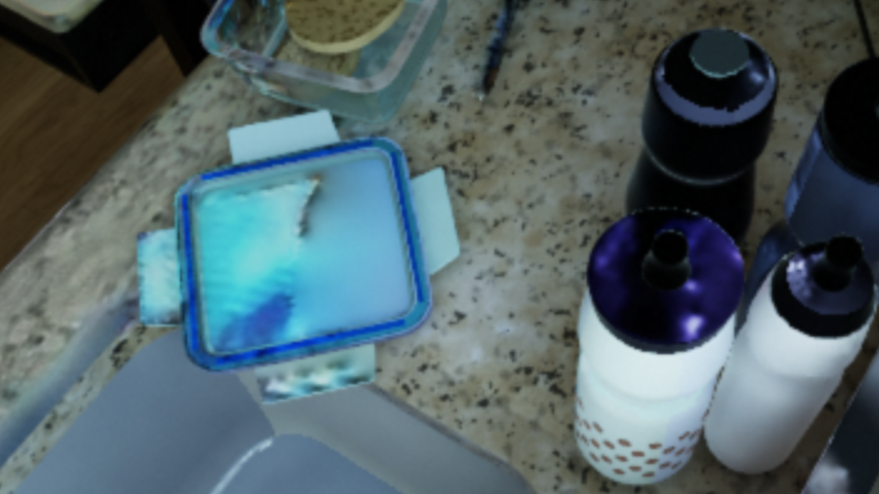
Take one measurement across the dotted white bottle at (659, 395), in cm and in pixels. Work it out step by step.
Real span ~ 7.7 cm
Opposite edges: (576, 380), (711, 405)
Apparent span = sqrt((711 - 576)**2 + (405 - 380)**2) = 137 px
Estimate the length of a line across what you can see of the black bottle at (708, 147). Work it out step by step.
Real span ~ 6.6 cm
Opposite edges: (642, 134), (758, 158)
Apparent span = sqrt((758 - 642)**2 + (158 - 134)**2) = 118 px
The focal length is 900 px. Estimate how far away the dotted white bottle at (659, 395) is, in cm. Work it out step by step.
Depth = focal length * real span / apparent span = 900 * 7.7 / 137 = 50.6 cm
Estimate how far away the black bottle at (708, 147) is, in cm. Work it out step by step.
Depth = focal length * real span / apparent span = 900 * 6.6 / 118 = 50.3 cm
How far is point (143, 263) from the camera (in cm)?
67.1
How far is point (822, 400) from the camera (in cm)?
48.4
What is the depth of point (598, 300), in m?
0.416
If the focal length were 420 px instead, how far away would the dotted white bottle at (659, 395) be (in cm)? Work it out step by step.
Depth = focal length * real span / apparent span = 420 * 7.7 / 137 = 23.6 cm
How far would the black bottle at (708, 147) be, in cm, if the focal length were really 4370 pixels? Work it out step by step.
Depth = focal length * real span / apparent span = 4370 * 6.6 / 118 = 244.4 cm
